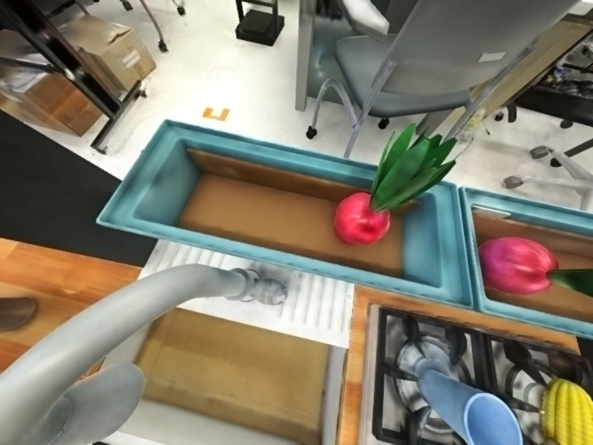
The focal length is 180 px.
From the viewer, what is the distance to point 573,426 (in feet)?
0.623

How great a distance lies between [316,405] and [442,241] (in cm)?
32.5

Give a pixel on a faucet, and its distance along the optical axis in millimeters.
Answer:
(254, 291), 217 millimeters

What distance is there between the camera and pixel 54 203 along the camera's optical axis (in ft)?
0.523

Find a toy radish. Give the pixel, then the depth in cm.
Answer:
[523,256], 13.1 cm

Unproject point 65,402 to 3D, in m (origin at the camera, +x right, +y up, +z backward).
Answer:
(-0.110, -0.086, -0.084)

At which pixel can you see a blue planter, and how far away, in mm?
[237,216], 184 mm

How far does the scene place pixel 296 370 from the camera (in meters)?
0.304

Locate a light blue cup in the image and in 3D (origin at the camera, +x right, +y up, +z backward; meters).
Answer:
[474, 425], at (0.182, -0.207, -0.181)

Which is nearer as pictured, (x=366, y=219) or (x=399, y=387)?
(x=366, y=219)

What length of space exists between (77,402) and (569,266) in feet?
1.330

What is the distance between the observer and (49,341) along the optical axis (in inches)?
2.36

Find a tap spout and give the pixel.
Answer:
(61,414)

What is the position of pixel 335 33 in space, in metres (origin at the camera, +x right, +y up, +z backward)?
(0.205, 0.995, -0.932)

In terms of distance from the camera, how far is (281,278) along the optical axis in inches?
10.85

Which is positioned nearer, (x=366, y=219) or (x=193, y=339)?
(x=366, y=219)

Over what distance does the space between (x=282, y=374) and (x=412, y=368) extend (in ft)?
0.660

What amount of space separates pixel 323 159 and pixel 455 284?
14.0 cm

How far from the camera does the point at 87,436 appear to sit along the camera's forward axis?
96mm

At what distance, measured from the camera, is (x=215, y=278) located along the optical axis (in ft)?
0.385

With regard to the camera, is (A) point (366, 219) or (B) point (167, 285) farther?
(A) point (366, 219)

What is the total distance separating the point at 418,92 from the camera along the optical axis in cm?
53.2
